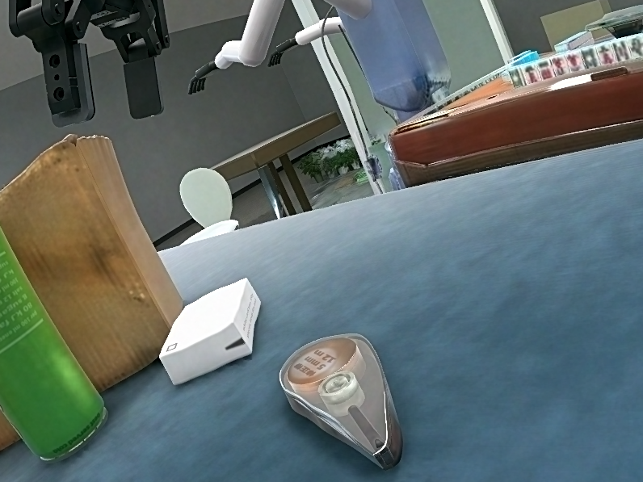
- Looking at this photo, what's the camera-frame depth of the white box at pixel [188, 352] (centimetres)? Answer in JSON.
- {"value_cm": 27.3}
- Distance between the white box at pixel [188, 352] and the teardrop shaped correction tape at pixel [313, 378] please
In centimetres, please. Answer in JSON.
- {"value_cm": 10.6}
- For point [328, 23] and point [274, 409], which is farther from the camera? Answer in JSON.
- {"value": "point [328, 23]"}
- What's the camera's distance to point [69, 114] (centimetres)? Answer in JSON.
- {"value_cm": 22.2}
